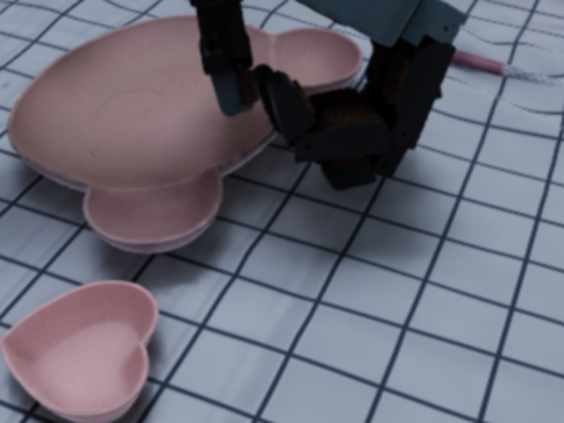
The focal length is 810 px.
Tell me which of the red pen and the pink heart dish sits nearer to the lens.
pink heart dish
Tell me if the pink heart dish would slide into a 10 centimetres opening without touching the sides. Yes or no?
yes
